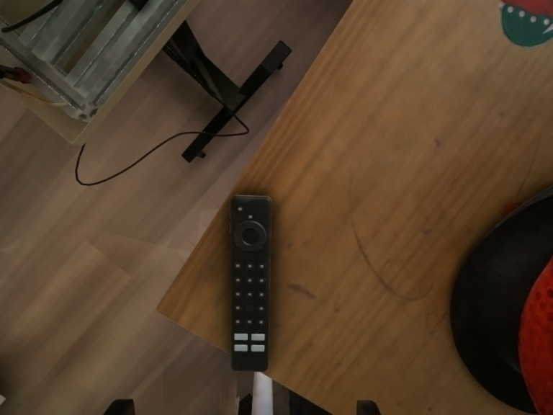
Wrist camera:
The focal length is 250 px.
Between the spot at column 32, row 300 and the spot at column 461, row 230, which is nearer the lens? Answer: spot at column 461, row 230
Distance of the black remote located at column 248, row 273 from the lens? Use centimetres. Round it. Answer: 20
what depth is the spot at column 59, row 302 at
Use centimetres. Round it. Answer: 120
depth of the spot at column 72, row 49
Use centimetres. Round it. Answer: 37
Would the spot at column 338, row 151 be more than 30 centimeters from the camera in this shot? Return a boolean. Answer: False
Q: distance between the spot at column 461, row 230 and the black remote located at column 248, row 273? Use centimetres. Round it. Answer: 19
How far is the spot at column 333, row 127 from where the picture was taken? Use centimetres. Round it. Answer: 20
